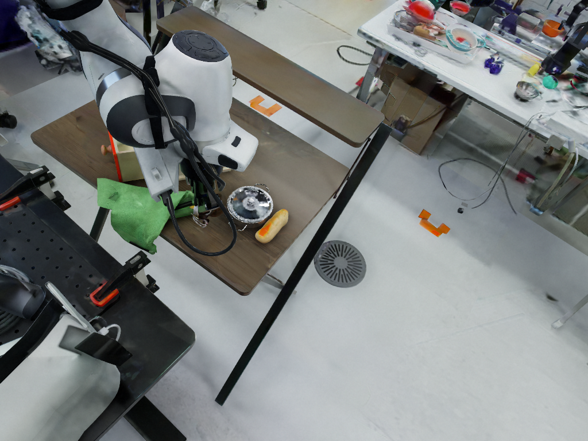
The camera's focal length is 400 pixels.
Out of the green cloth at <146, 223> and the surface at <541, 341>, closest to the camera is the green cloth at <146, 223>.
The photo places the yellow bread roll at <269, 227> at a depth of 86.3 cm.
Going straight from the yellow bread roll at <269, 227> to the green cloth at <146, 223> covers 25.1 cm.
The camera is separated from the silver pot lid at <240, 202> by 87.7 cm.
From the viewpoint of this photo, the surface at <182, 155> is 62.1 cm away.
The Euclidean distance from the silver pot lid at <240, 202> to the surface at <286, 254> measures 83.5 cm.
